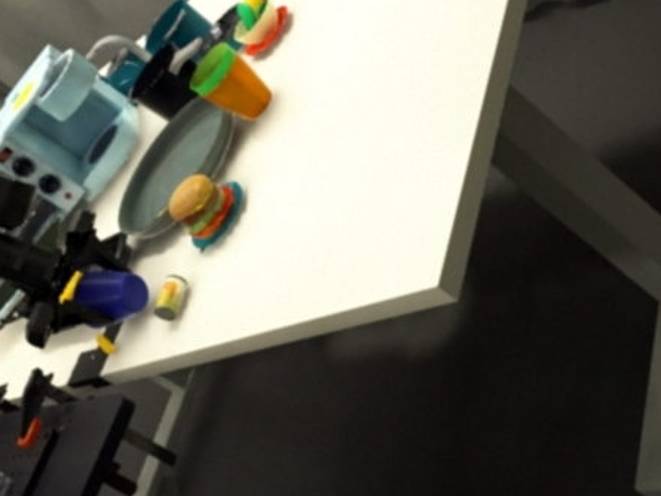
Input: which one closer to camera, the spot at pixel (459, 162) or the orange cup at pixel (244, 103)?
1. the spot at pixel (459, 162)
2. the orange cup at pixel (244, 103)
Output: 1. the spot at pixel (459, 162)
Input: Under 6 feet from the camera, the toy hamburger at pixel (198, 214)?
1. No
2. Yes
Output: 2. Yes
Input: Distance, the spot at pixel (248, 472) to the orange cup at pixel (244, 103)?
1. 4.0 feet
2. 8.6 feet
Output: 1. 4.0 feet
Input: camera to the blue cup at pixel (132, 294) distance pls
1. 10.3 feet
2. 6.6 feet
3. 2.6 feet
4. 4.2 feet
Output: 4. 4.2 feet
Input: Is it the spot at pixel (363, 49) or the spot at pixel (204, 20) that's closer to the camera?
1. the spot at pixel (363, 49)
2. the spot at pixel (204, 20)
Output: 1. the spot at pixel (363, 49)
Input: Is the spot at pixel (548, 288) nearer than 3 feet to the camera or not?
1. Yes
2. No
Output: 2. No
